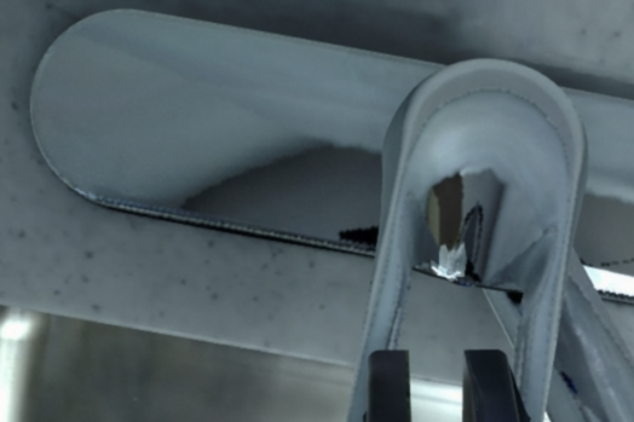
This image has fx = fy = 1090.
<question>What's the left-right and up-down distance between where the gripper is pointing and the chrome faucet lever handle at (508,145)?
a: right: 1.7 cm, down: 3.0 cm
b: right: 1.7 cm, up: 3.0 cm</question>
<answer>b</answer>
<question>Which is the shorter reach from the fingertips, the spot at (86,71) or the spot at (318,198)?
a: the spot at (86,71)
b: the spot at (318,198)</question>
<answer>b</answer>
<question>Can you see if the faucet base plate at (157,128) is left of the fingertips?
a: Yes
b: No</question>
<answer>a</answer>
<question>Project the fingertip-to-faucet base plate at (157,128) vector onto the approach axis: how long is it?
a: 14.7 cm
b: 29.9 cm</question>
<answer>a</answer>
<question>The chrome faucet lever handle at (508,145) — depth?
a: 101.4 cm
b: 47.4 cm
c: 22.1 cm</question>
<answer>c</answer>
